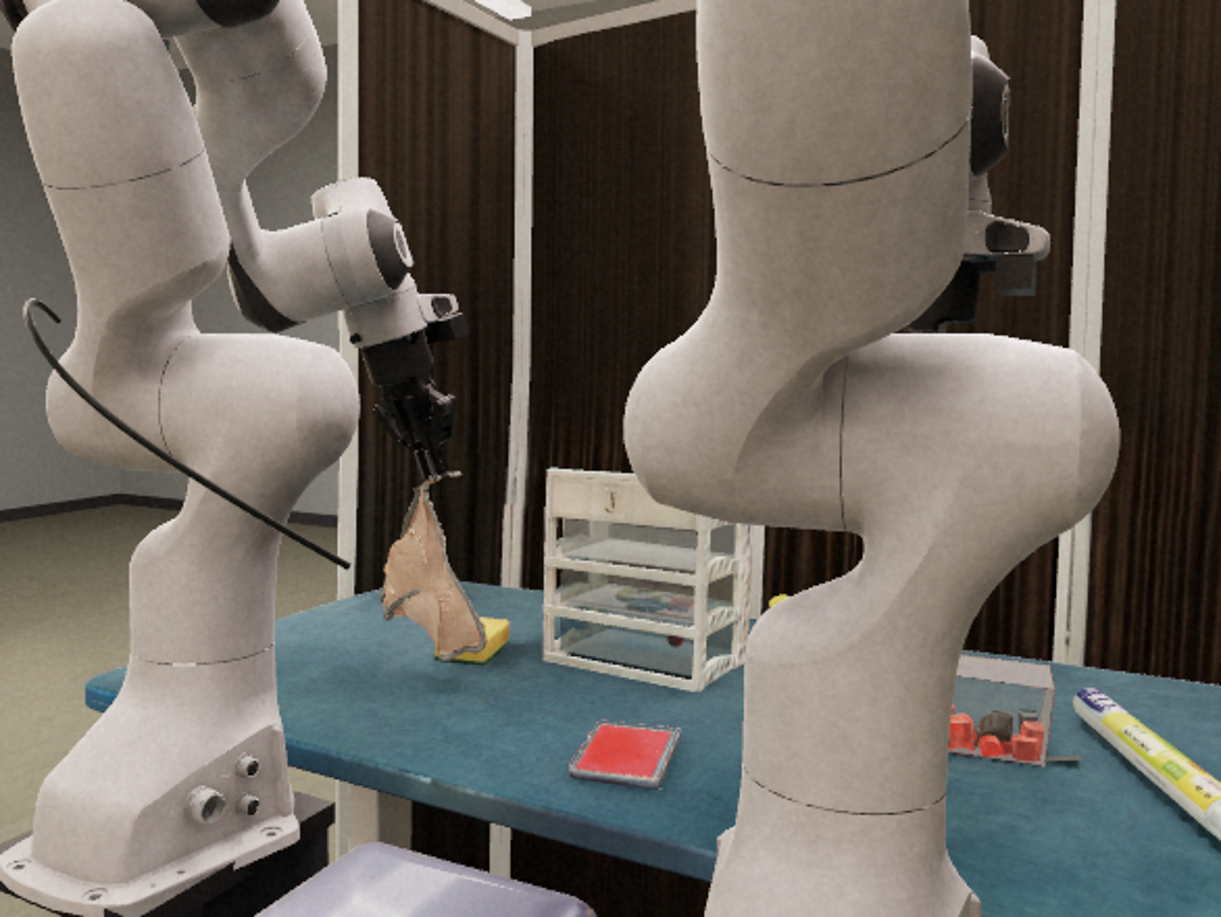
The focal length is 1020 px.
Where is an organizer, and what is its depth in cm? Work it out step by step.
Pixel: (686, 584)
Endpoints: (544, 577), (749, 584)
Size in pixels = √((749 - 544)² + (584 - 577)²) = 205 px
True size ≈ 25.6 cm
Distance = focal length · true size / size in pixels = 1020 · 25.6 / 205 = 127.4 cm
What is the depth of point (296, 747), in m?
1.011
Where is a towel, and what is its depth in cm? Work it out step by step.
Pixel: (432, 607)
Endpoints: (404, 518), (445, 660)
Size in pixels = √((445 - 404)² + (660 - 518)²) = 148 px
True size ≈ 17.5 cm
Distance = focal length · true size / size in pixels = 1020 · 17.5 / 148 = 120.6 cm
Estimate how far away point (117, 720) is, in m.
0.763
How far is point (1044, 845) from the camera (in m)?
0.812
